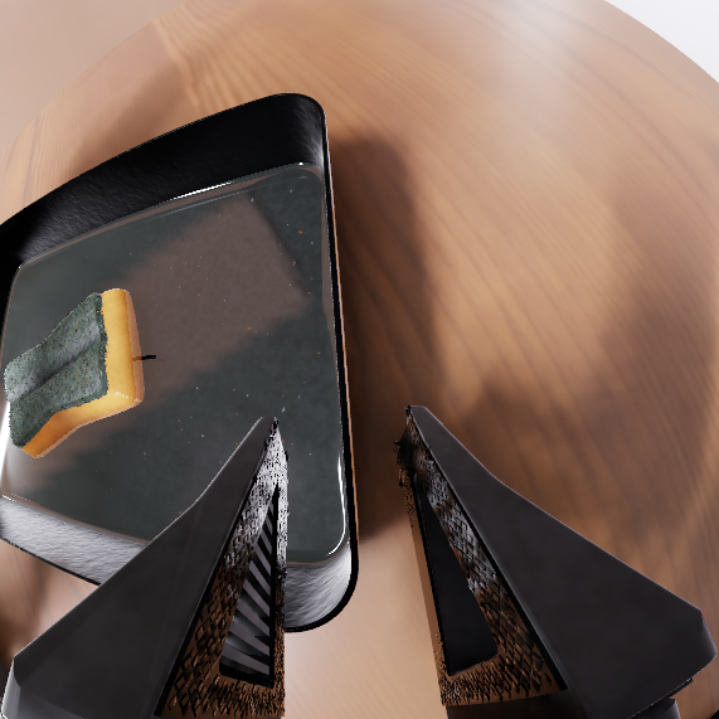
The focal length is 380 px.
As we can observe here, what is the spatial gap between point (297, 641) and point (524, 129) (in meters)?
0.253

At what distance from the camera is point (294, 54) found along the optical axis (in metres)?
0.191

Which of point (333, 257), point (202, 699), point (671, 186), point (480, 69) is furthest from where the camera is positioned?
point (480, 69)

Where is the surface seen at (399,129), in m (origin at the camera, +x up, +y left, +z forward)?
(0.114, -0.022, 0.161)

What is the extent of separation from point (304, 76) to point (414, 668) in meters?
0.310

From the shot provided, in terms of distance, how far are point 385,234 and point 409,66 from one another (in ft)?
0.399

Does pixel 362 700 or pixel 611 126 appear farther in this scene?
pixel 611 126

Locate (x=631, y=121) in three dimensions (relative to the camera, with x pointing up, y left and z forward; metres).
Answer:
(0.125, -0.155, 0.140)

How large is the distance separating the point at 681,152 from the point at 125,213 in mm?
316

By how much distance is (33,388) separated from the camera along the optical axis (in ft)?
0.476

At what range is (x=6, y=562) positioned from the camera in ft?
0.507

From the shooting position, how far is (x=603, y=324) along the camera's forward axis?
0.416 ft

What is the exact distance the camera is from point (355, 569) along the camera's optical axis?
0.083 m

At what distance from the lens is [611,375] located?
0.403ft

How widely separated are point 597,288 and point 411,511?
115 mm

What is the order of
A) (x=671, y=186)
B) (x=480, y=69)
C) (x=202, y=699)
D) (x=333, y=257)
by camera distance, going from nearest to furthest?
(x=202, y=699) → (x=333, y=257) → (x=671, y=186) → (x=480, y=69)

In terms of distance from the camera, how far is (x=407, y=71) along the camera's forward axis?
0.558 feet

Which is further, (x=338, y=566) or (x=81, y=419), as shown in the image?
(x=81, y=419)

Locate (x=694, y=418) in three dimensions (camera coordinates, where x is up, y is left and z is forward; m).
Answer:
(-0.029, -0.138, 0.111)

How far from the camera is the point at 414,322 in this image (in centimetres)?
14.1

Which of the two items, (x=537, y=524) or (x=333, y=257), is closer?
(x=537, y=524)

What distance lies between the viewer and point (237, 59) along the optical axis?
20.3 cm

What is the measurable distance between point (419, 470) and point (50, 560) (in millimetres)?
147
